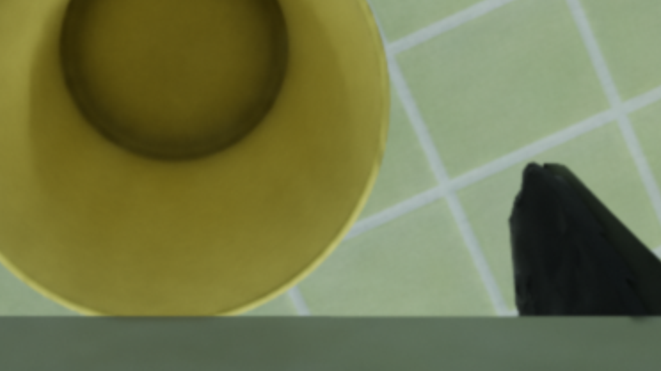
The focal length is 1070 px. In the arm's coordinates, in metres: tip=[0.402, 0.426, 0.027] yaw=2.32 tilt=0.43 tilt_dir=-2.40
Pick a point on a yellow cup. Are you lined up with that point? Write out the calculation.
Yellow cup: pixel (176, 29)
Going straight down, the gripper lands at: (182, 93)
Gap right in the picture ≈ -0.001 m
Gap up in the picture ≈ 0.016 m
Picture right, in the arm's axes = (cos(yaw), sin(yaw)) = (cos(2.32), sin(2.32)) = (-0.681, 0.732)
Picture up, in the arm's axes = (-sin(yaw), cos(yaw)) = (-0.732, -0.681)
Move = gap right × picture right + gap up × picture up = -0.001 × (-0.681, 0.732) + 0.016 × (-0.732, -0.681) = (-0.011, -0.012) m
New position = tip + move = (0.402, 0.426) + (-0.011, -0.012) = (0.391, 0.414) m
Length of the move = √((-0.011)² + (-0.012)²) = 0.016 m
Lined up (within 0.02 m)? 0.016 < 0.02, so yes
